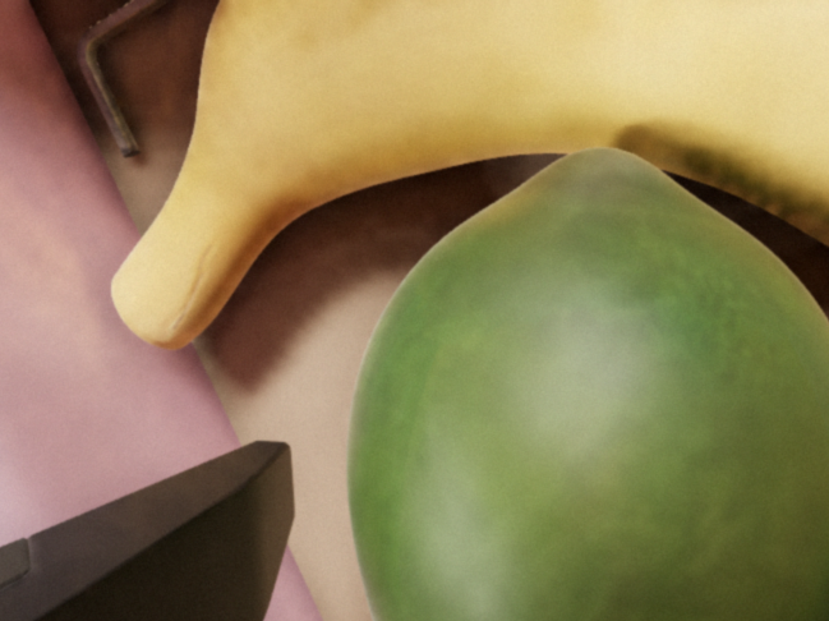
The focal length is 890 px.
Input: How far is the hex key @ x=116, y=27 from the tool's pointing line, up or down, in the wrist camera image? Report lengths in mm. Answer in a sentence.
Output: In the wrist view, the vertical jog that puts the tool tip in line with the hex key @ x=116, y=27 is 55 millimetres up.
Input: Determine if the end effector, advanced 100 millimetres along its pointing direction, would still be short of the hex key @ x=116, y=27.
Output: No
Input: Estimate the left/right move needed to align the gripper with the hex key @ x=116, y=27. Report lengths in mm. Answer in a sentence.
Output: To line the gripper up with the hex key @ x=116, y=27, it needs to move 71 millimetres left.
